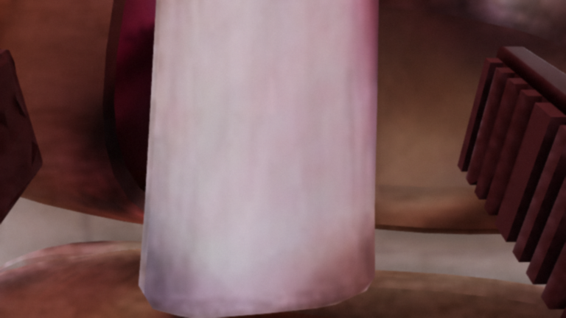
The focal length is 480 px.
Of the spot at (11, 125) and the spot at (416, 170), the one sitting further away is the spot at (416, 170).
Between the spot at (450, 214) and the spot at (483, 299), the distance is 2.6 cm.
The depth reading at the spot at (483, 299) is 13.7 cm.
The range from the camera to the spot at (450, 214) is 14.0 cm.
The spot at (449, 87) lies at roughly 14.4 cm from the camera.
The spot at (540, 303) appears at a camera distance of 13.3 cm.
